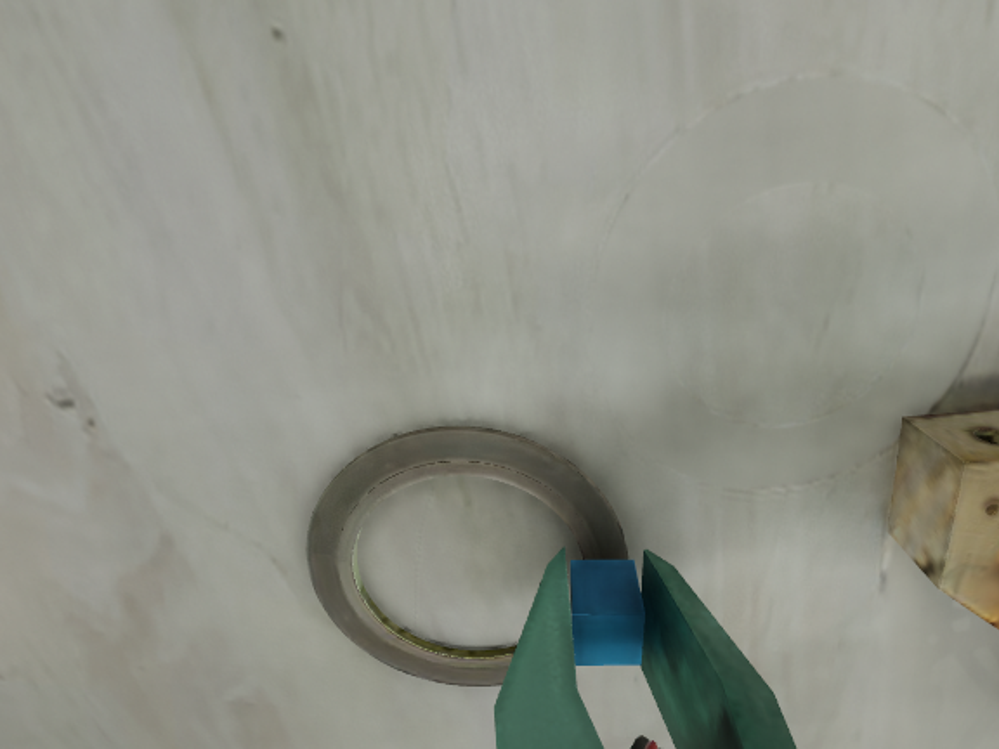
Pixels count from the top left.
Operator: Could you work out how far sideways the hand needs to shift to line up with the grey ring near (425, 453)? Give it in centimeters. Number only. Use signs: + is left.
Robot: 4.5
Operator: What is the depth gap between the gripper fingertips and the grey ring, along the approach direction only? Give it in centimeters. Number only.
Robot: 1.4
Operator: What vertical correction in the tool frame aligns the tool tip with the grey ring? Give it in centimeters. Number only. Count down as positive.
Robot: -4.2
